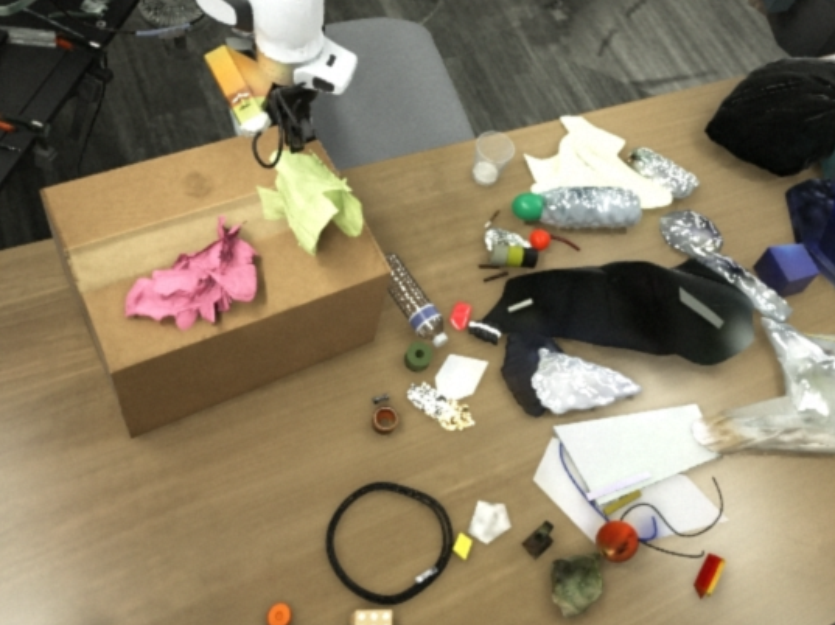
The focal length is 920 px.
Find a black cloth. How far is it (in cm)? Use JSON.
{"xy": [571, 299], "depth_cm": 190.1}
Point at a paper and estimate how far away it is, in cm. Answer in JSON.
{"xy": [470, 370], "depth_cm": 179.7}
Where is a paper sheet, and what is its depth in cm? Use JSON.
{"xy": [667, 501], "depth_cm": 176.1}
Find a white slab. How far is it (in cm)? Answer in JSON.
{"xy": [650, 443], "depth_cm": 180.5}
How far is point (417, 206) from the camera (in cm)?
197.4
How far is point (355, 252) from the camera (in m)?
1.571
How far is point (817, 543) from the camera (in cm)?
180.0
